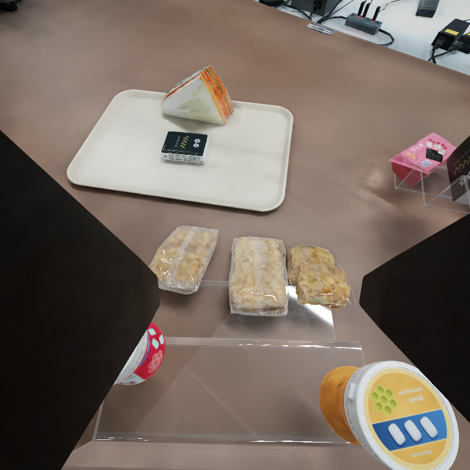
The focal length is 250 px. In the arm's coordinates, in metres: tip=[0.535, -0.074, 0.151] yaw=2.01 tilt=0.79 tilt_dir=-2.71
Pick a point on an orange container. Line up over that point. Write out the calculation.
Orange container: at (327, 397)
Where the gripper would land: (244, 341)
Gap right in the image ≈ 0.062 m
Gap up in the image ≈ -0.044 m
Image right, in the arm's axes = (cos(yaw), sin(yaw)) = (cos(2.01), sin(2.01)) = (-0.425, 0.905)
Image up, in the arm's axes = (-sin(yaw), cos(yaw)) = (-0.905, -0.425)
Move = gap right * image right + gap up * image up = 0.062 * (-0.425, 0.905) + (-0.044) * (-0.905, -0.425) = (0.013, 0.075) m
Target = tip + move = (0.535, -0.074) + (0.013, 0.075) = (0.548, 0.001) m
Distance to move = sqrt(0.013^2 + 0.075^2) = 0.076 m
Lined up to begin with (within 0.02 m)? 0.076 >= 0.02, so no
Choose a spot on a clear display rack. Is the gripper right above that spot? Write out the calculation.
Clear display rack: at (432, 194)
Where the gripper would land: (244, 341)
Gap right in the image ≈ 0.241 m
Gap up in the image ≈ 0.170 m
Image right, in the arm's axes = (cos(yaw), sin(yaw)) = (cos(2.01), sin(2.01)) = (-0.425, 0.905)
Image up, in the arm's axes = (-sin(yaw), cos(yaw)) = (-0.905, -0.425)
Move = gap right * image right + gap up * image up = 0.241 * (-0.425, 0.905) + 0.170 * (-0.905, -0.425) = (-0.256, 0.146) m
Target = tip + move = (0.535, -0.074) + (-0.256, 0.146) = (0.279, 0.072) m
Distance to move = sqrt((-0.256)^2 + 0.146^2) = 0.295 m
Lined up (within 0.02 m)? 0.295 >= 0.02, so no
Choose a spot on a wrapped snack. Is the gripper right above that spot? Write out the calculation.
Wrapped snack: at (256, 262)
Where the gripper would land: (244, 341)
Gap right in the image ≈ 0.019 m
Gap up in the image ≈ 0.098 m
Image right, in the arm's axes = (cos(yaw), sin(yaw)) = (cos(2.01), sin(2.01)) = (-0.425, 0.905)
Image up, in the arm's axes = (-sin(yaw), cos(yaw)) = (-0.905, -0.425)
Move = gap right * image right + gap up * image up = 0.019 * (-0.425, 0.905) + 0.098 * (-0.905, -0.425) = (-0.097, -0.024) m
Target = tip + move = (0.535, -0.074) + (-0.097, -0.024) = (0.438, -0.098) m
Distance to move = sqrt((-0.097)^2 + (-0.024)^2) = 0.100 m
Lined up (within 0.02 m)? 0.100 >= 0.02, so no
